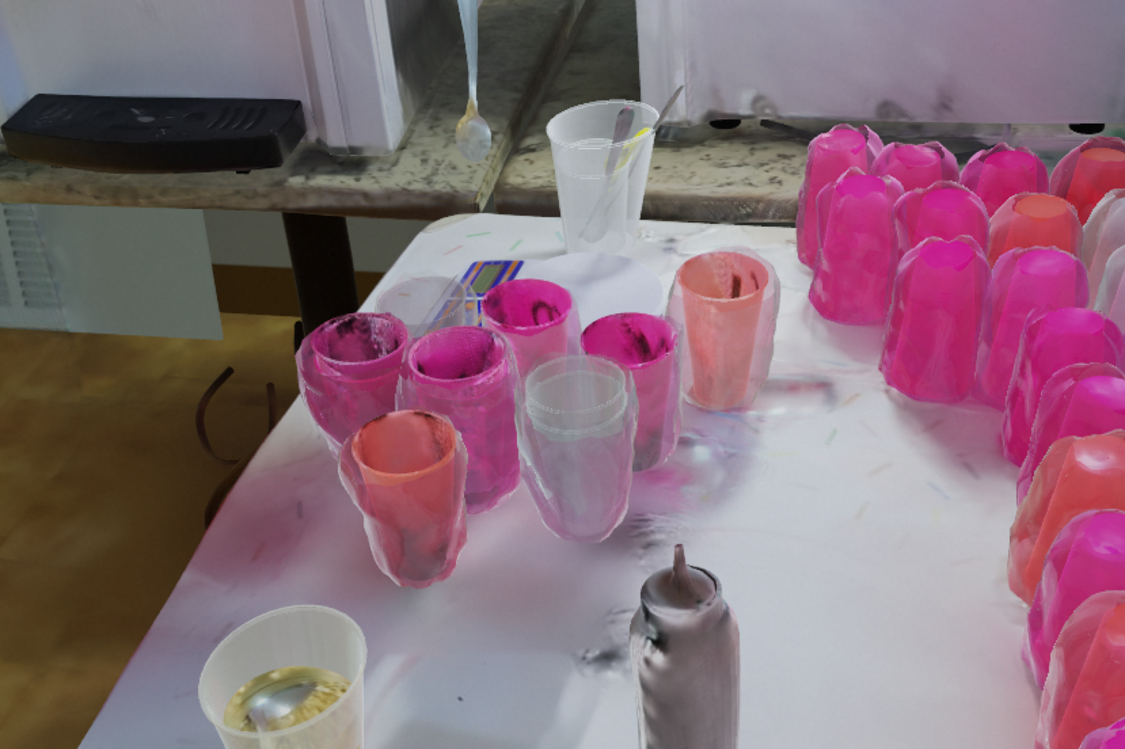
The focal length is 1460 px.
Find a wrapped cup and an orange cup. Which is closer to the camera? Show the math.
Wrapped cup: pixel (855, 272), depth: about 128.1 cm
Orange cup: pixel (410, 509), depth: about 101.9 cm
Compare the depths: 101.9 < 128.1
Answer: orange cup
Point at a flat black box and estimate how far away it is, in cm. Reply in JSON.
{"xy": [152, 156], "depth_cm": 153.9}
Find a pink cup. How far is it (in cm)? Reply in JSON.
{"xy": [377, 350], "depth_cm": 116.4}
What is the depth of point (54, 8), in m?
1.58
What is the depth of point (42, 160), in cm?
158.3
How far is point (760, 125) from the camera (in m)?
1.60
